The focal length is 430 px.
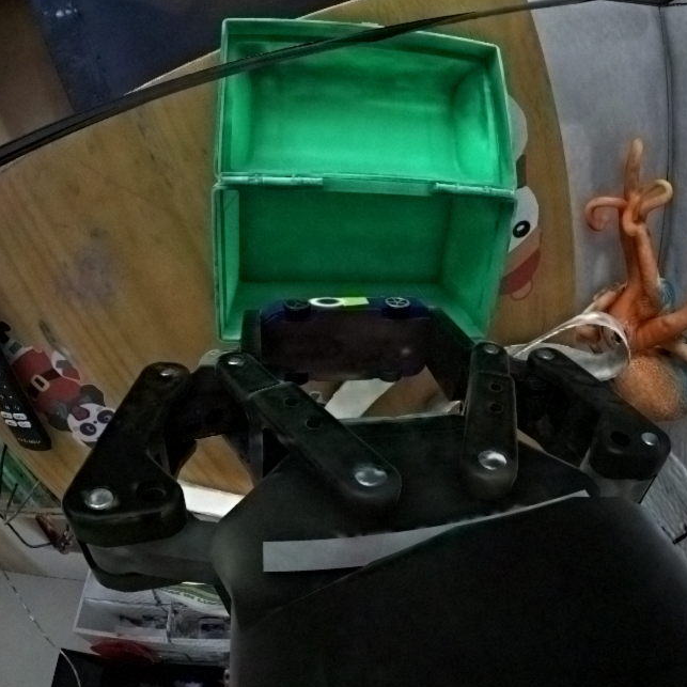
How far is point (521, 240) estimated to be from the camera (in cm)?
26.4

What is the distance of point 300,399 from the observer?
3.79 inches

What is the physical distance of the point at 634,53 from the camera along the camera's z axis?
653mm

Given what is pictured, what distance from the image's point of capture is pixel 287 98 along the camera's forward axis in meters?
0.188

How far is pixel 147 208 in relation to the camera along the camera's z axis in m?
0.212

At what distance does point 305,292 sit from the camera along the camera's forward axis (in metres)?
0.240

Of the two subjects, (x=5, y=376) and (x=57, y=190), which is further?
(x=5, y=376)

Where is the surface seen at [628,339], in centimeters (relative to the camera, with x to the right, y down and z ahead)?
(68.8, 2.0, 87.9)

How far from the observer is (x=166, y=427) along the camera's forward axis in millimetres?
110

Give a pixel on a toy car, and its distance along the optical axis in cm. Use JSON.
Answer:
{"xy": [286, 336], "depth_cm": 15.7}

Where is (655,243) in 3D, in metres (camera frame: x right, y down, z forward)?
(0.859, -0.221, 0.932)

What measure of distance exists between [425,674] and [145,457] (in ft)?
0.223

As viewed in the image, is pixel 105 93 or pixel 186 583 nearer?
pixel 186 583

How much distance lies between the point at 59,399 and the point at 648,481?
348mm

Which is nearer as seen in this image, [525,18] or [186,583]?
[525,18]

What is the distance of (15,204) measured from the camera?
192mm

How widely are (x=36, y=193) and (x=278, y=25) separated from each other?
0.169 metres

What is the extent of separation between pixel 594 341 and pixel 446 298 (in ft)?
2.873
